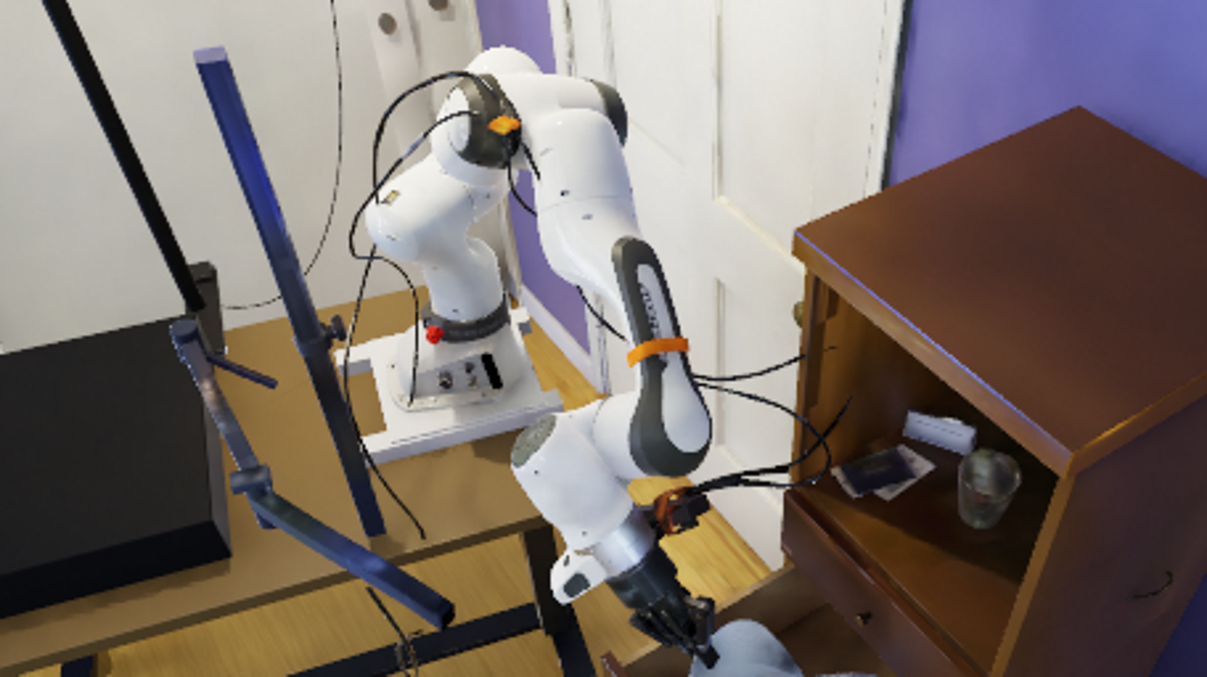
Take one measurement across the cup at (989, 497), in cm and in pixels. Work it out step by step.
True size: about 9.1 cm
Edge pixels: (989, 449), (989, 526)
Apparent size = 526 - 449 = 77 px
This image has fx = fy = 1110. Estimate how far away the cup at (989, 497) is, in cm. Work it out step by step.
Depth = focal length * true size / apparent size = 1110 * 9.1 / 77 = 131.2 cm
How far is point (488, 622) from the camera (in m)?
2.38
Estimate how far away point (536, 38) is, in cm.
241.9
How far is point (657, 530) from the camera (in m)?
1.26
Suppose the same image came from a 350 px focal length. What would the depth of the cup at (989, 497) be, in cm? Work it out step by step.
Depth = focal length * true size / apparent size = 350 * 9.1 / 77 = 41.4 cm
